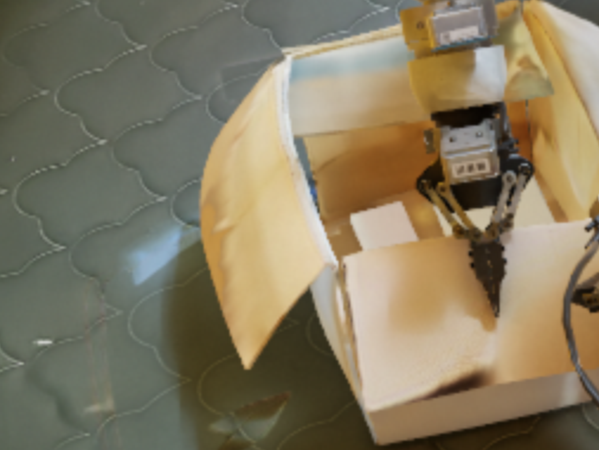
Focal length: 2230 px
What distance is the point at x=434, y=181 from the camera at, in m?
~1.77 metres
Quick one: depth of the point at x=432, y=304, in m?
~1.80 metres
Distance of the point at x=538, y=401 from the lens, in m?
~1.93 metres
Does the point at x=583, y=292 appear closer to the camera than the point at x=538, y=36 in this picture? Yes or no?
yes
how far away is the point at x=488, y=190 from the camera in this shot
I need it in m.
~1.77 metres
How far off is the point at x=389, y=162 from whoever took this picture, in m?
~2.16 metres
